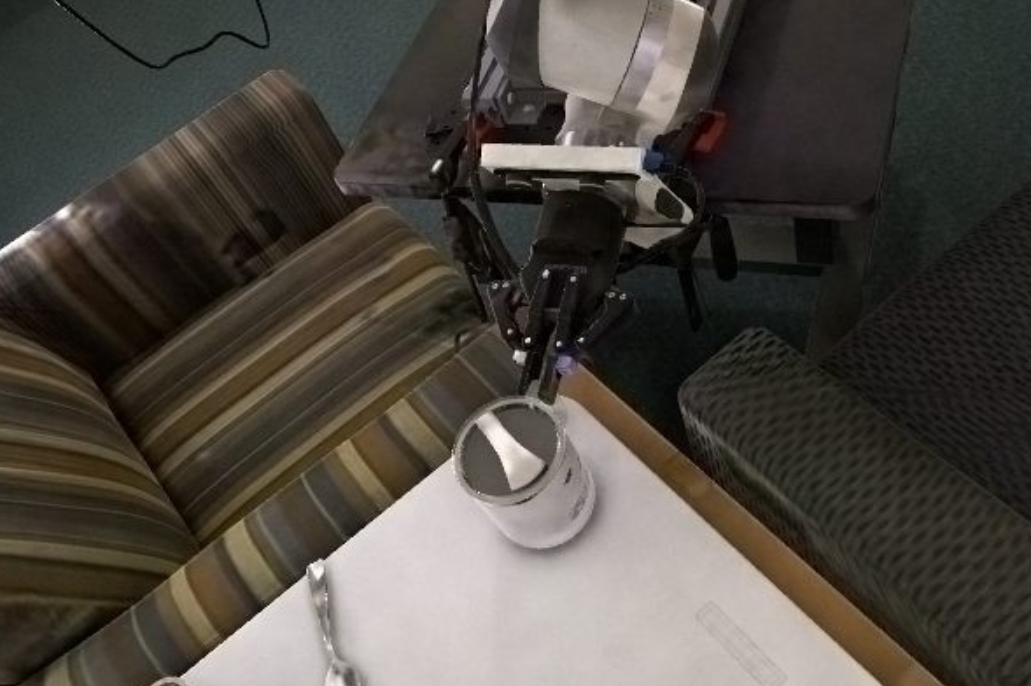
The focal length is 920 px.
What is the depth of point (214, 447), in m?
1.255
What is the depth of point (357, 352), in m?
1.282
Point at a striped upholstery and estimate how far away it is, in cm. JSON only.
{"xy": [14, 562], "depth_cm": 88.5}
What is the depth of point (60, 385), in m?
1.223
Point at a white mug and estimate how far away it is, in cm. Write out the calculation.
Pixel: (534, 518)
Edge pixels: (504, 532), (588, 470)
Size in pixels = √((588 - 504)² + (532 - 470)²) = 104 px
Physical size ≈ 8.4 cm
Distance = focal length × physical size / size in pixels = 920 × 8.4 / 104 = 74.3 cm
